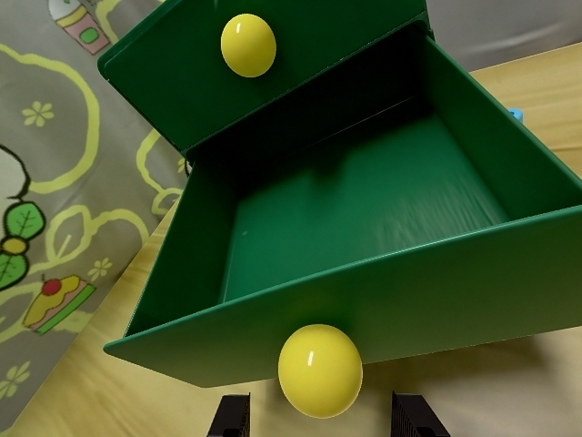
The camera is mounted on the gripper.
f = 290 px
Q1. I'm trying to tell which is farther from the camera, the point at (415, 381) or the point at (61, 400).
(A) the point at (415, 381) (B) the point at (61, 400)
A1. B

Q2. How far is the point at (417, 66) from where the picture was taken?
(A) 0.093 m (B) 0.143 m (C) 0.219 m
A2. C

Q3. Estimate how far the point at (415, 381) lies from the point at (417, 66) in the physical scene.
(A) 0.404 m (B) 0.224 m
A3. B

Q4. I'd like to know which is nearer the camera: the point at (122, 297) or the point at (193, 405).
(A) the point at (122, 297) (B) the point at (193, 405)
A4. B

Q5. Tell me the distance between the point at (373, 131) and the point at (122, 297).
(A) 0.436 m (B) 0.222 m
A5. A

Q6. If I'm looking through this camera, how far away is the point at (373, 131)?
(A) 1.148 m (B) 0.244 m (C) 0.529 m
A6. B

